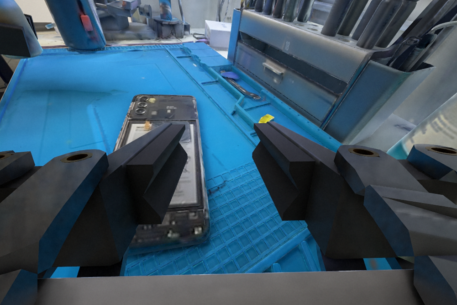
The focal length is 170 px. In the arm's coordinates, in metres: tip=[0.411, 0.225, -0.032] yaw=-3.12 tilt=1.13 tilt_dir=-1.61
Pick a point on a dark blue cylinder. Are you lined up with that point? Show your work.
Dark blue cylinder: at (85, 34)
Spot straight below the gripper: (212, 186)
Error right in the picture: about -0.210 m
Error up in the picture: about 0.253 m
Picture right, in the arm's axes = (cos(yaw), sin(yaw)) = (cos(-3.12), sin(-3.12)) = (-1.000, -0.022)
Picture up, in the arm's axes = (-sin(yaw), cos(yaw)) = (0.022, -1.000)
Move = error right * picture right + error up * picture up = -0.210 * (-1.000, -0.022) + 0.253 * (0.022, -1.000) = (0.216, -0.248) m
New position = tip + move = (0.411, 0.225) + (0.216, -0.248) = (0.627, -0.023) m
Length of the move = sqrt(0.216^2 + (-0.248)^2) = 0.329 m
Lined up (within 0.02 m)? 0.329 >= 0.02, so no
